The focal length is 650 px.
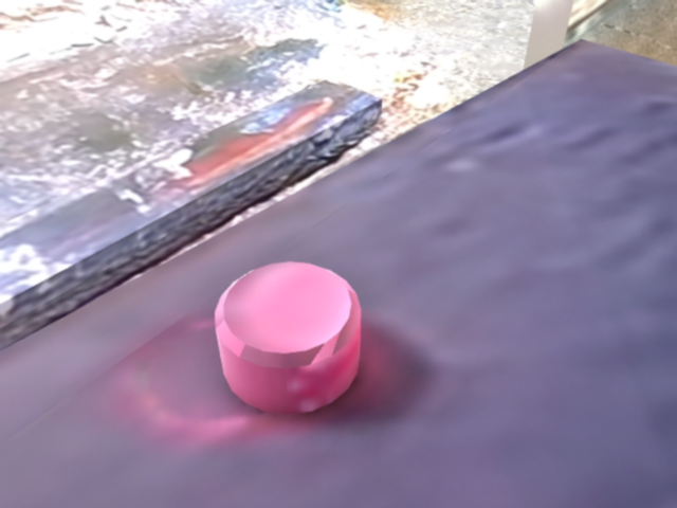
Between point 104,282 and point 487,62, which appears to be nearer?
point 104,282

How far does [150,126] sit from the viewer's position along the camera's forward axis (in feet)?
5.889

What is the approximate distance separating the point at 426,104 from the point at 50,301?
1148 millimetres

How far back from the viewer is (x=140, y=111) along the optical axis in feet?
6.093

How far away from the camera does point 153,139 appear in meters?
1.745

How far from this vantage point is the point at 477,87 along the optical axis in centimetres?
197.1

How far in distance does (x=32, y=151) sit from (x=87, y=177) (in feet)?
0.692

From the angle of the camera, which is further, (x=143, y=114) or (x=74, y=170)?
(x=143, y=114)

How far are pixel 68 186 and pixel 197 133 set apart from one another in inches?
14.45

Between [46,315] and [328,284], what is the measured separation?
4.123 ft

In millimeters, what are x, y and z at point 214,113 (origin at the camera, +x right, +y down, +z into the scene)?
(-351, -396, 1848)

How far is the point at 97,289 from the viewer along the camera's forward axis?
4.302 feet

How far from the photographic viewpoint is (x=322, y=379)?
128mm

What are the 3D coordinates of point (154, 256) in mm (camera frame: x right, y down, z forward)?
(-389, 6, 1387)

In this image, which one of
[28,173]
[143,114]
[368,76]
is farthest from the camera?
[368,76]

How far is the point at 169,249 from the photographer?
140.5 cm

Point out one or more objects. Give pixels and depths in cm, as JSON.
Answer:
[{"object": "pink bottle cap", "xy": [269, 356], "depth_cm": 12.3}]

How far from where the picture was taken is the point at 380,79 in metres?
2.007
